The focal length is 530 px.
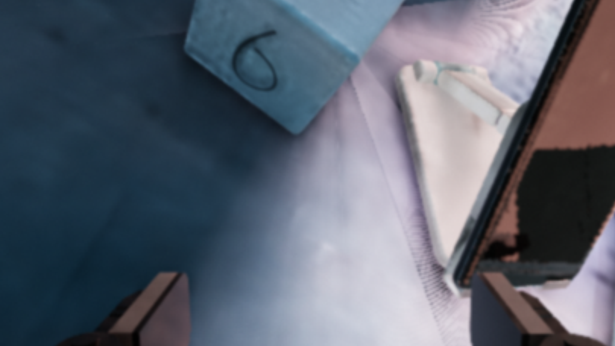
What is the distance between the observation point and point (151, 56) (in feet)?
0.814

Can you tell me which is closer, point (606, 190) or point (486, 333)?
point (486, 333)

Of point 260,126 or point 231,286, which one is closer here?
point 231,286

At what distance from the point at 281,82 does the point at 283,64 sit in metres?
0.011

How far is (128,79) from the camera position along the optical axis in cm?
24.0

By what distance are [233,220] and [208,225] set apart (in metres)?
0.011

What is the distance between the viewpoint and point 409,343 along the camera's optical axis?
23.8 cm

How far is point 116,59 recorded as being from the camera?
0.792ft

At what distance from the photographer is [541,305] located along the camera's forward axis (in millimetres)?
129

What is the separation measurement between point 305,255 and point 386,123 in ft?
0.293

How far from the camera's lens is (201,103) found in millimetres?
248

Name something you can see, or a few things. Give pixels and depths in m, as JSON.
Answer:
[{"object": "light blue numbered cube", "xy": [277, 58], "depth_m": 0.223}]

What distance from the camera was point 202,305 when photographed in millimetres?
213

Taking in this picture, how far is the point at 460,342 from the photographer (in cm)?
24.8

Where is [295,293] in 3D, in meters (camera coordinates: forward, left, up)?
(0.229, 0.005, -0.052)

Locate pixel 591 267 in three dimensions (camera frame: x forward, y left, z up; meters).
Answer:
(0.295, -0.160, -0.053)

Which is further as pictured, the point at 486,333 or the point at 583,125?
the point at 583,125

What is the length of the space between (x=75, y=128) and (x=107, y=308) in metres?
0.076
